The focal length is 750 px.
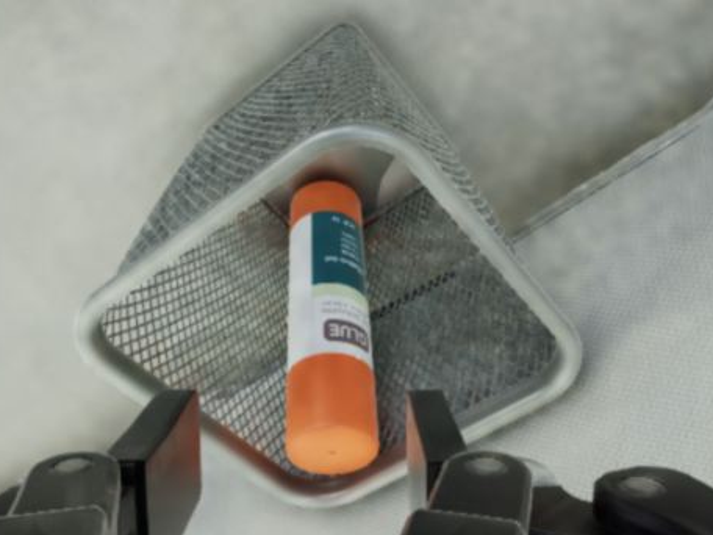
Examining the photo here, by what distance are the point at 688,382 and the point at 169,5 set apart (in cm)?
19.2

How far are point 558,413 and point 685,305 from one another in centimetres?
4.2

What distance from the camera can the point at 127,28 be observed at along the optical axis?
251mm

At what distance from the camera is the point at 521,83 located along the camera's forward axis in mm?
256

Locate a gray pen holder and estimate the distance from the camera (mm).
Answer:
(297, 144), 151 mm

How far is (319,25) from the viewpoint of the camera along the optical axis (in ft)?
0.814

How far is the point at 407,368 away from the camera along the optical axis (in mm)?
235

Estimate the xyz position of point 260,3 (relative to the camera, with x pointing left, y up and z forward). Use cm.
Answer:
(3.2, 8.6, 24.6)

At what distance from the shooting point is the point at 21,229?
287 millimetres

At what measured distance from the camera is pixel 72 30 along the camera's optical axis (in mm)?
255

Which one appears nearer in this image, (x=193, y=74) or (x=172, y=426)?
(x=172, y=426)

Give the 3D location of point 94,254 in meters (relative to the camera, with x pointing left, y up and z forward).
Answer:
(0.102, 0.005, 0.293)

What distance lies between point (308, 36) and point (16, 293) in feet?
0.510

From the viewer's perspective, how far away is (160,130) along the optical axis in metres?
0.266

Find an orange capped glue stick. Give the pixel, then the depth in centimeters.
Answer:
(329, 218), 26.1 centimeters

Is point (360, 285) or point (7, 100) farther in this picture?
point (7, 100)

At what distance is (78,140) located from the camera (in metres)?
0.271

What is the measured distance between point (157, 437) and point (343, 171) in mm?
175

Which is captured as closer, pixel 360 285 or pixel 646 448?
pixel 646 448
